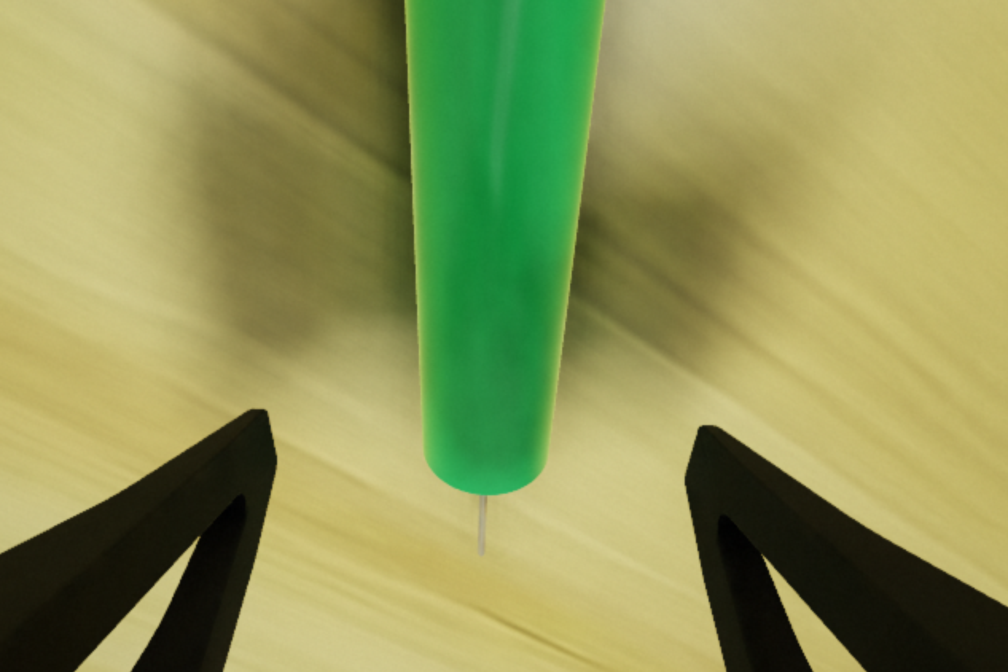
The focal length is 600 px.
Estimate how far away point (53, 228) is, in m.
0.131
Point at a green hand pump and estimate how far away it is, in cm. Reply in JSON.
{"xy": [470, 26], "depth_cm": 7.9}
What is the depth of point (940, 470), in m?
0.157
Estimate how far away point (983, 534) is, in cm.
16.9
